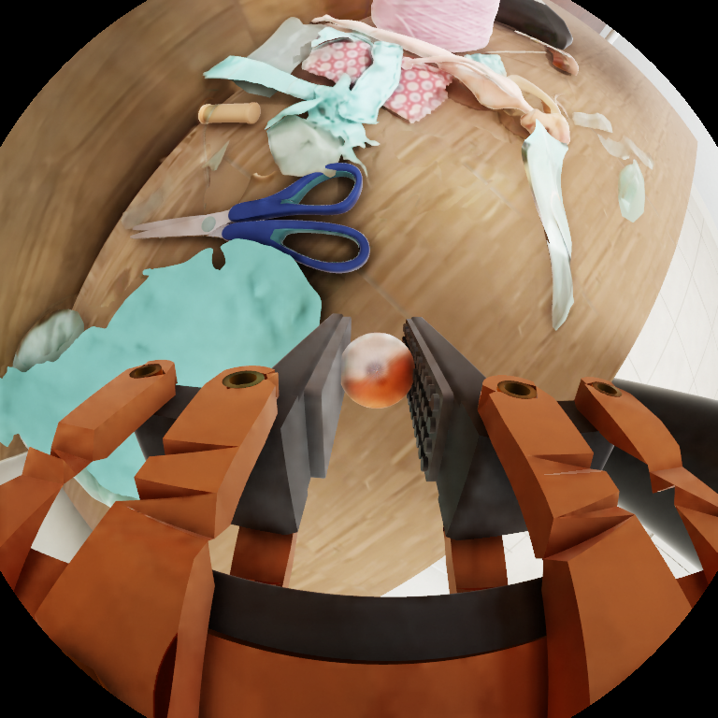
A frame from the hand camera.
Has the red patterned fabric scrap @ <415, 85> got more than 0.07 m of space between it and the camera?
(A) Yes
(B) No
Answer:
(A)
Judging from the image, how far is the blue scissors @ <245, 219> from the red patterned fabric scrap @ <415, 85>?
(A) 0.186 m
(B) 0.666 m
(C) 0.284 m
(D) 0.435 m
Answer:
(A)
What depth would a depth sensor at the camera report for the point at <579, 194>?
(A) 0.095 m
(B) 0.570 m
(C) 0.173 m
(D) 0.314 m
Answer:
(C)
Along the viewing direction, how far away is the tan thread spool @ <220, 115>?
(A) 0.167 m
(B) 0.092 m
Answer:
(A)
